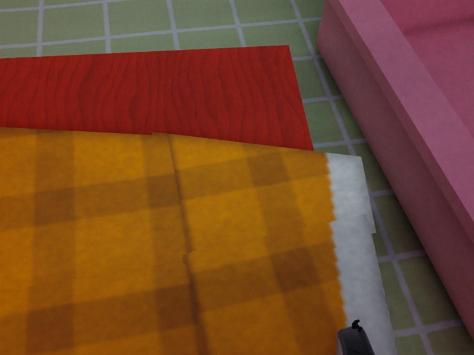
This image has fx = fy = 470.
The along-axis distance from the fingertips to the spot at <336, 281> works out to 4.4 cm.
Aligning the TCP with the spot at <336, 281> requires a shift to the left.
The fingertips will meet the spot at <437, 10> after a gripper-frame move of 9.1 cm right, 10.9 cm up and 24.4 cm forward.
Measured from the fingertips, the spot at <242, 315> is 5.7 cm away.
